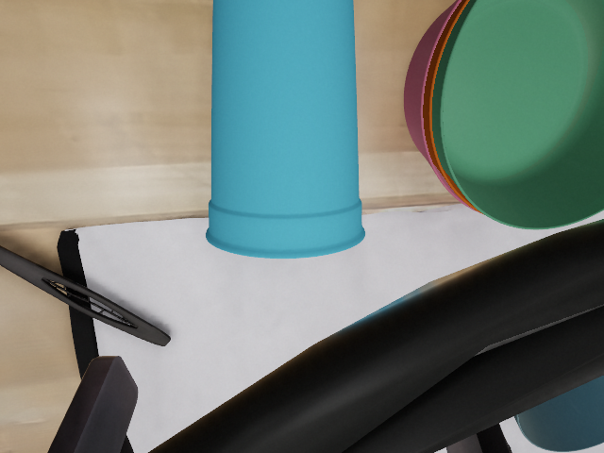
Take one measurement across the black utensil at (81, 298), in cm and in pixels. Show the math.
Actual size ≈ 1.5 cm
Endpoints: (76, 309), (88, 287)
Apparent size = √((88 − 76)² + (309 − 287)²) = 25 px
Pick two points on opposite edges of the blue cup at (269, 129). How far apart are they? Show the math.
Actual size ≈ 6.0 cm
Endpoints: (211, 129), (357, 129)
Apparent size = 357 − 211 = 146 px
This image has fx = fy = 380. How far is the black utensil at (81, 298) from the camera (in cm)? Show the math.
Distance = focal length × actual size ÷ apparent size = 380 × 1.5 ÷ 25 = 22.8 cm
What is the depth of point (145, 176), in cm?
19.9
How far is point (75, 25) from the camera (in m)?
0.171
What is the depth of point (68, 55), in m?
0.174
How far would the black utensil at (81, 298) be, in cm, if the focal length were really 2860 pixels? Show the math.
Distance = focal length × actual size ÷ apparent size = 2860 × 1.5 ÷ 25 = 171.6 cm
